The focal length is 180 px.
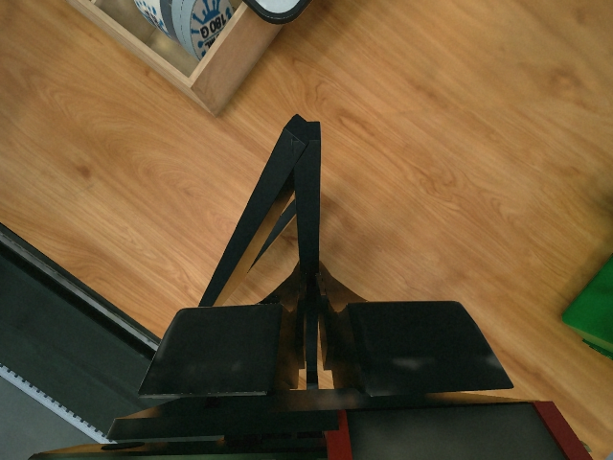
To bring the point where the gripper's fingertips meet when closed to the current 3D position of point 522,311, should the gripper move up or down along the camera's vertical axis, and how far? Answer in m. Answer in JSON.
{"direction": "down", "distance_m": 0.082}

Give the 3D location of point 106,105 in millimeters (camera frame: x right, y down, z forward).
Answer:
(-240, -149, 219)

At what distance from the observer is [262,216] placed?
9.4 centimetres

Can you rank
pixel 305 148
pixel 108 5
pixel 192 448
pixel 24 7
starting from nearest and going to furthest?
pixel 192 448 < pixel 305 148 < pixel 108 5 < pixel 24 7

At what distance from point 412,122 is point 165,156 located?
0.990 feet

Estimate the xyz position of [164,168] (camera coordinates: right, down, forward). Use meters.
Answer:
(-0.174, -0.075, 0.222)

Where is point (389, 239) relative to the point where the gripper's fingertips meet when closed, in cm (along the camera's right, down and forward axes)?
(10.1, -1.0, 8.3)

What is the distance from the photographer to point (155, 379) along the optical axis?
0.093 ft

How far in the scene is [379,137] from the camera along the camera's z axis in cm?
22.0

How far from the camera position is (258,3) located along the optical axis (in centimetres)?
15.9

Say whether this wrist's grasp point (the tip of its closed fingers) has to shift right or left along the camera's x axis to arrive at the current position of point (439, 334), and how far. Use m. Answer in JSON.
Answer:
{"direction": "right", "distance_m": 0.019}

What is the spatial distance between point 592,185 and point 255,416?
415mm

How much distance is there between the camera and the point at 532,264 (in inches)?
8.95

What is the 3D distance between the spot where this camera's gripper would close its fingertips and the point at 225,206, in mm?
140

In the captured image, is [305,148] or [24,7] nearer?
[305,148]

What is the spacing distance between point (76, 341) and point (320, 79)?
0.444m

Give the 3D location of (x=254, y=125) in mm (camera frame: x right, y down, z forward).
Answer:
(-63, -126, 219)

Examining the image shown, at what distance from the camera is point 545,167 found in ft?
0.725

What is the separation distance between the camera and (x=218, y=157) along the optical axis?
0.221 metres

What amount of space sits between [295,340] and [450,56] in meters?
0.335

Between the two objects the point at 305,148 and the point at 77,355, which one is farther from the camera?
the point at 77,355

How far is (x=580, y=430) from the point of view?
23.9cm

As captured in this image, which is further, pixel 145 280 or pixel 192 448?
pixel 145 280

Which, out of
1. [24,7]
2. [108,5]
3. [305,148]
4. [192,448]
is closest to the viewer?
[192,448]

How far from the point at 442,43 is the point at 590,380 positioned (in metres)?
0.463

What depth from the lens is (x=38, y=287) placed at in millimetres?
227

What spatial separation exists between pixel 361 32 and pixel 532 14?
19.9 cm
